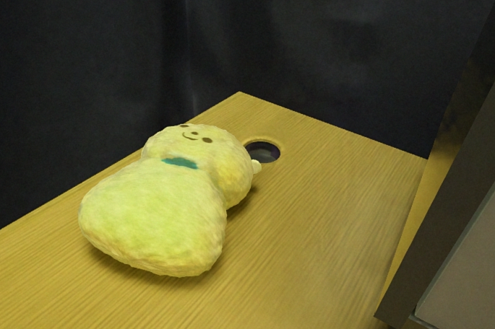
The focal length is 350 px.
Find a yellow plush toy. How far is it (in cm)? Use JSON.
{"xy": [187, 219], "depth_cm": 31.4}
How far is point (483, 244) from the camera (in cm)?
15.3
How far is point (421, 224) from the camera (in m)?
0.162
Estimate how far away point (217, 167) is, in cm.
37.5
